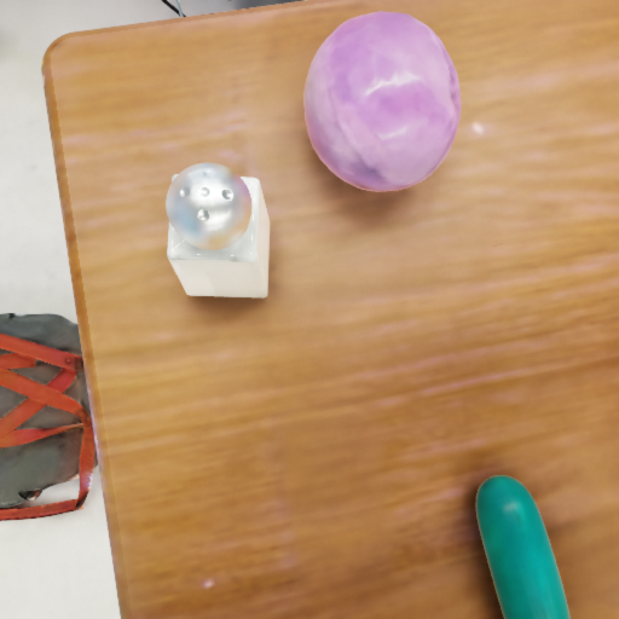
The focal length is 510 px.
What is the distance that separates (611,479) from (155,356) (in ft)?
0.667

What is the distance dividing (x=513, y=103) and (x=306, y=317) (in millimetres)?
142

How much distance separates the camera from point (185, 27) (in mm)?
237

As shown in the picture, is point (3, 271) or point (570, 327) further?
point (3, 271)

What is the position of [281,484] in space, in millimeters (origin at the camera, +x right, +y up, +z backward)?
(-12, -72, -213)

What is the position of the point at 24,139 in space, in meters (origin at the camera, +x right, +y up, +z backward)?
(-0.554, 0.331, -1.000)

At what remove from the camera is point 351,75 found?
17.9 cm

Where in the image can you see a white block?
(200, 233)

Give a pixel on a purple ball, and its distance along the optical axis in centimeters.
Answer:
(398, 137), 18.2 centimeters

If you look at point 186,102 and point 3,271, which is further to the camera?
point 3,271

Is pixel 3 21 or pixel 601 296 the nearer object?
pixel 601 296

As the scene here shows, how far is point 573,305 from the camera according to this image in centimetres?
23.2

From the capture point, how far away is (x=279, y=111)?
23.5 centimetres

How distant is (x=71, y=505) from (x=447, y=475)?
2.901 feet

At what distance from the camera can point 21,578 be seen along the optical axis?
0.896 meters

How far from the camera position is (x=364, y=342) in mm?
223

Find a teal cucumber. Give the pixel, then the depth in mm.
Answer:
[502,501], 201 mm

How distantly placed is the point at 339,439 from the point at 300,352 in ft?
0.132

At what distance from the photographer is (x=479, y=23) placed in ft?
0.813

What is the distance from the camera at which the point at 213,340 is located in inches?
8.62
